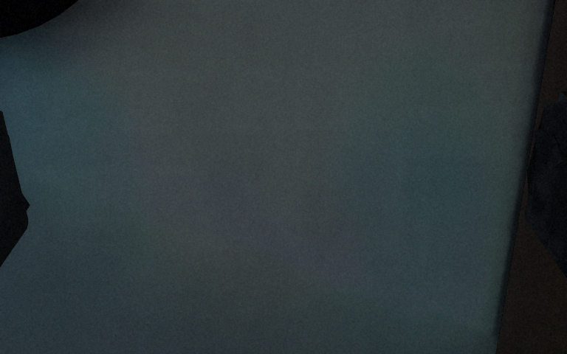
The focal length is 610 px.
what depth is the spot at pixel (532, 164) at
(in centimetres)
7.1
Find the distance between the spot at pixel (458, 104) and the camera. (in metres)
0.130
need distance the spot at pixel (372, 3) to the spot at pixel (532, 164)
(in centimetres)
6.0
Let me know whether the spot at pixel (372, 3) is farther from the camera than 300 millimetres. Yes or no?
No
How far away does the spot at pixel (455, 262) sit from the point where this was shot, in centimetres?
14.8
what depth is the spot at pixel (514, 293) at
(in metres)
0.151
